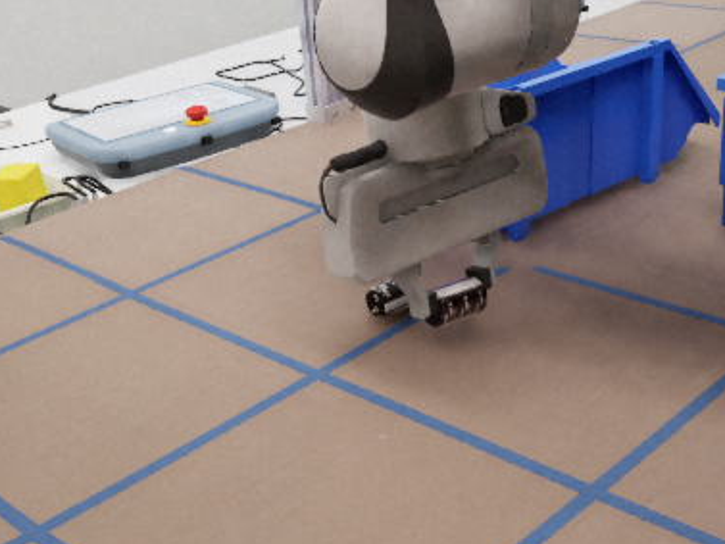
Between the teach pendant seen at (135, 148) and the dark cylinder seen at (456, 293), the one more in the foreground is the dark cylinder.
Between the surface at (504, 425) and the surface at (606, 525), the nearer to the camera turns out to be the surface at (606, 525).
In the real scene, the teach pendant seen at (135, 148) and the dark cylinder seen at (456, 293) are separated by 74.2 centimetres, point to point.
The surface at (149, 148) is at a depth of 146.9 centimetres.
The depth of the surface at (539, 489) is 67.4 centimetres.
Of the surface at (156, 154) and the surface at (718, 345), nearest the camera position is the surface at (718, 345).
